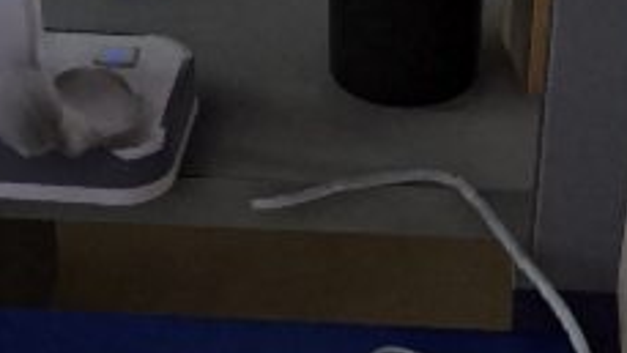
The distance between the lens and the tall black cylinder at (423, 53) is 802 millimeters.
The straight-line distance between the tall black cylinder at (423, 53) and the spot at pixel (299, 165) is 71 millimeters.
Between the spot at pixel (614, 39) and the spot at pixel (50, 280), the one lying at greater depth is the spot at pixel (50, 280).
